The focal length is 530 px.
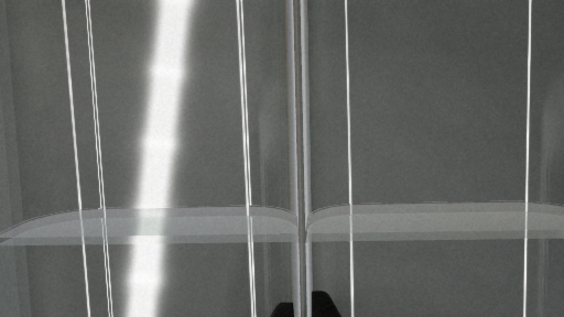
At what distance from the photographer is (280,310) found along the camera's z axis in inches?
4.01

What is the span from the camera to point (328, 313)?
0.093 meters

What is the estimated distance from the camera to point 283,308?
0.338ft

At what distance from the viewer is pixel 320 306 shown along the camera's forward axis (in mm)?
96

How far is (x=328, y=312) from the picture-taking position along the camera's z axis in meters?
0.094
